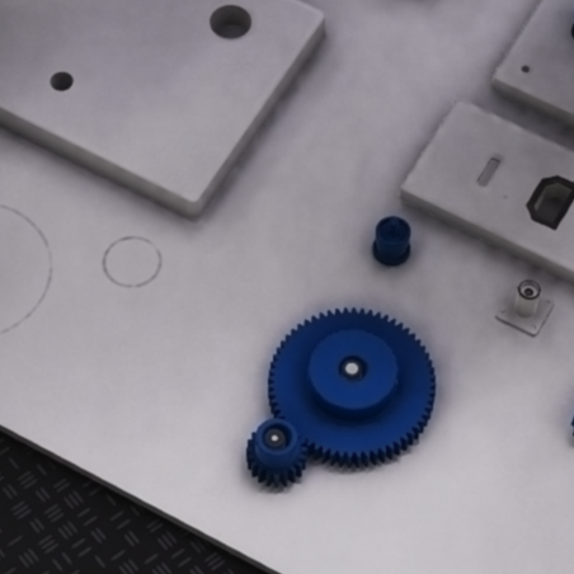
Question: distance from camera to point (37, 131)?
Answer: 82.8 cm

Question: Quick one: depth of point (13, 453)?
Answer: 77.7 cm

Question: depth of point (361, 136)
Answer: 84.0 cm

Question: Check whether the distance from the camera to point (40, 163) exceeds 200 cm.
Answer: no

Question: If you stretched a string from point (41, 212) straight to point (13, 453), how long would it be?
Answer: 10.1 cm

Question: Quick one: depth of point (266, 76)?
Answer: 83.8 cm

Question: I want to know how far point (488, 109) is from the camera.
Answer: 84.7 cm

